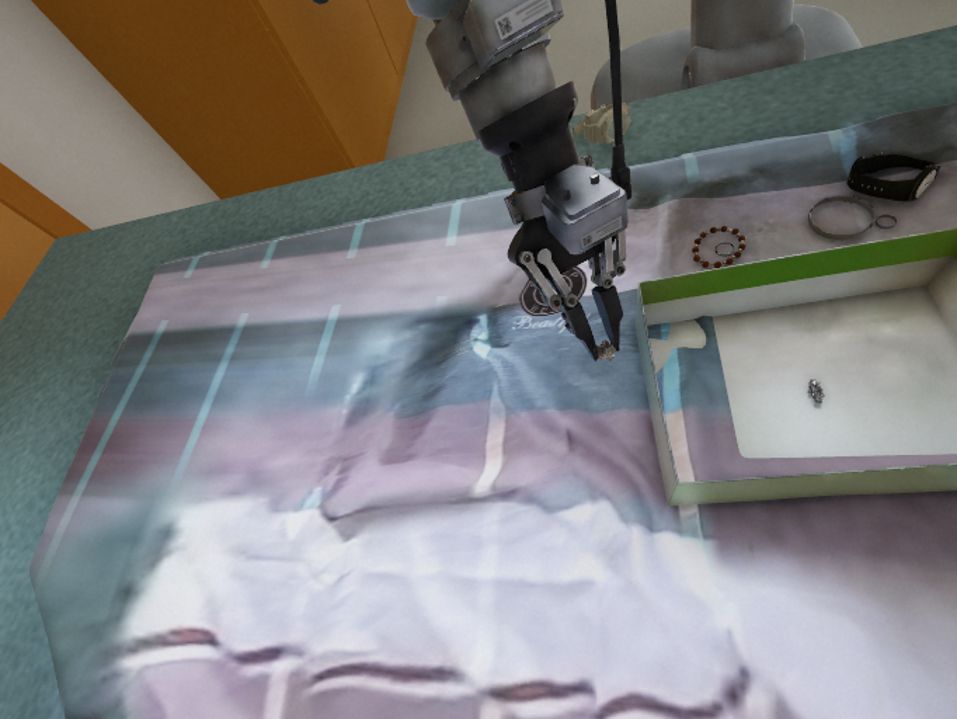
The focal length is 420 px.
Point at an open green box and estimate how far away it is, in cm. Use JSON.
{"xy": [874, 351], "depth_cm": 39.2}
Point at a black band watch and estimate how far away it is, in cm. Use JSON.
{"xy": [897, 194], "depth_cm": 44.3}
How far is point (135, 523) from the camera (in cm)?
52.0
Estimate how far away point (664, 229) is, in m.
0.51
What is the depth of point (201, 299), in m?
0.69
